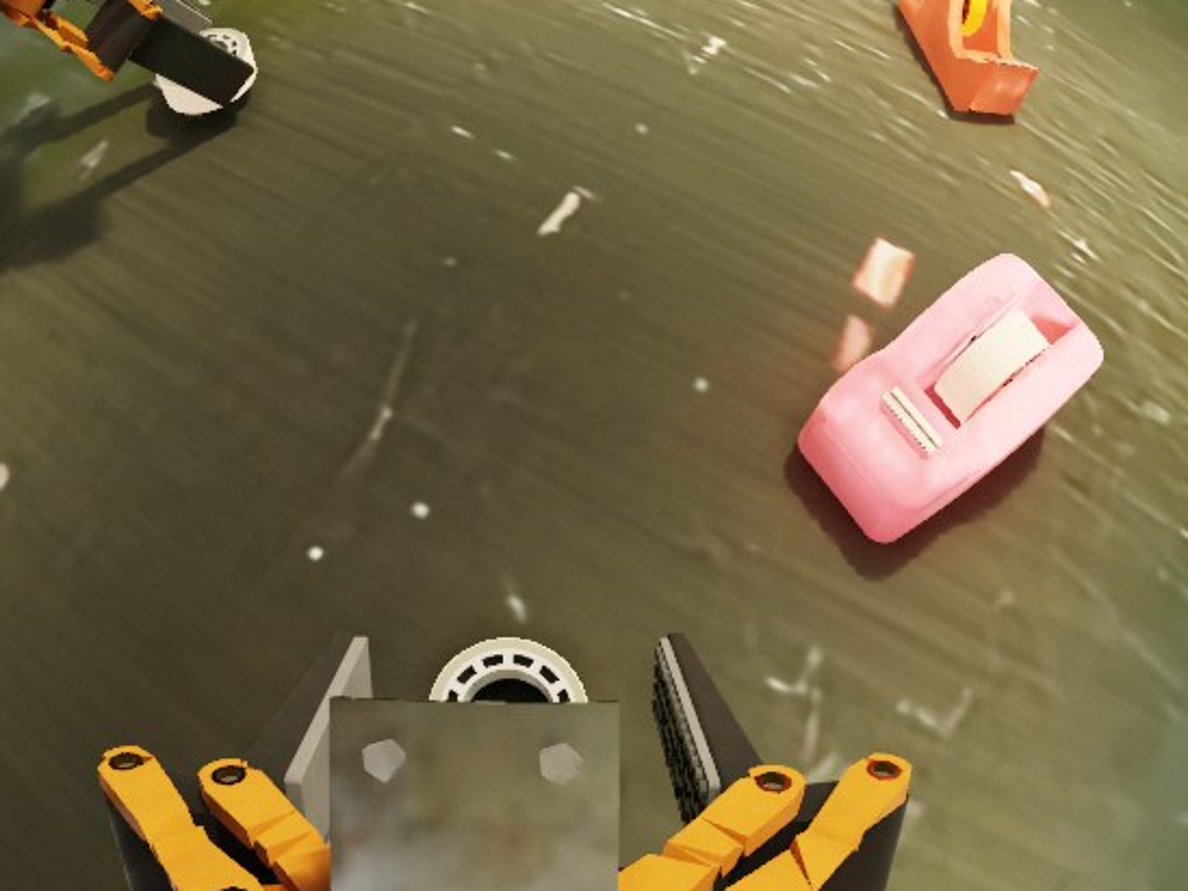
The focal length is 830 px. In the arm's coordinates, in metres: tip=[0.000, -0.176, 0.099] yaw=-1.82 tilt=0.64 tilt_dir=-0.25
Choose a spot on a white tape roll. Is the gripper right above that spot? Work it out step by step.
White tape roll: pixel (465, 670)
Going straight down, the gripper lands at: (515, 679)
Offset right in the image ≈ -0.013 m
Offset up in the image ≈ 0.000 m
Image right, in the arm's axes = (cos(yaw), sin(yaw)) = (cos(-1.82), sin(-1.82)) = (-0.247, -0.969)
Image up, in the arm's axes = (-sin(yaw), cos(yaw)) = (0.969, -0.247)
Move = offset right × image right + offset up × image up = -0.013 × (-0.247, -0.969) + 0.000 × (0.969, -0.247) = (0.003, 0.013) m
Target = tip + move = (0.000, -0.176) + (0.003, 0.013) = (0.003, -0.163) m
Length of the move = √(0.003² + 0.013²) = 0.013 m
Lined up (within 0.02 m)? 0.013 < 0.02, so yes
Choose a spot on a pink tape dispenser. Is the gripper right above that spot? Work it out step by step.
Pink tape dispenser: pixel (874, 436)
Going straight down, the gripper lands at: (515, 679)
Offset right in the image ≈ 0.105 m
Offset up in the image ≈ 0.061 m
Image right, in the arm's axes = (cos(yaw), sin(yaw)) = (cos(-1.82), sin(-1.82)) = (-0.247, -0.969)
Image up, in the arm's axes = (-sin(yaw), cos(yaw)) = (0.969, -0.247)
Move = offset right × image right + offset up × image up = 0.105 × (-0.247, -0.969) + 0.061 × (0.969, -0.247) = (0.033, -0.117) m
Target = tip + move = (0.000, -0.176) + (0.033, -0.117) = (0.033, -0.293) m
Length of the move = √(0.033² + (-0.117)²) = 0.122 m
Lined up (within 0.02 m)? 0.122 ≥ 0.02, so no
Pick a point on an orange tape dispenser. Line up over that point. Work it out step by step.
Orange tape dispenser: pixel (957, 70)
Going straight down, the gripper lands at: (515, 679)
Offset right in the image ≈ 0.206 m
Offset up in the image ≈ 0.259 m
Image right, in the arm's axes = (cos(yaw), sin(yaw)) = (cos(-1.82), sin(-1.82)) = (-0.247, -0.969)
Image up, in the arm's axes = (-sin(yaw), cos(yaw)) = (0.969, -0.247)
Move = offset right × image right + offset up × image up = 0.206 × (-0.247, -0.969) + 0.259 × (0.969, -0.247) = (0.200, -0.264) m
Target = tip + move = (0.000, -0.176) + (0.200, -0.264) = (0.200, -0.440) m
Length of the move = √(0.200² + (-0.264)²) = 0.331 m
Lined up to begin with (within 0.02 m)? 0.331 ≥ 0.02, so no
